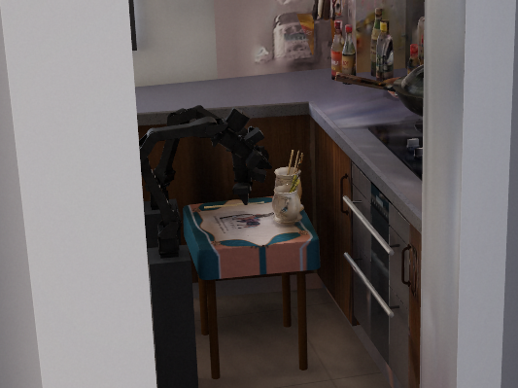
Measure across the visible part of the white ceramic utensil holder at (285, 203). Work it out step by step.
Actual size ~ 10.0 cm
Opposite edges: (274, 195), (301, 195)
Size in the image = 301 - 274 = 27 px
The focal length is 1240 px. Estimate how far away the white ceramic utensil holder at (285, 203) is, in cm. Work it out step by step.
Distance = focal length * actual size / size in the image = 1240 * 10.0 / 27 = 459.3 cm
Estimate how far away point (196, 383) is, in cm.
430.5
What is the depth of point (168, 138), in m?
4.04
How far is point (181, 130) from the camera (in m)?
4.04
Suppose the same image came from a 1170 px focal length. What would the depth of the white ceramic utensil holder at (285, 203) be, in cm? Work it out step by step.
Distance = focal length * actual size / size in the image = 1170 * 10.0 / 27 = 433.3 cm
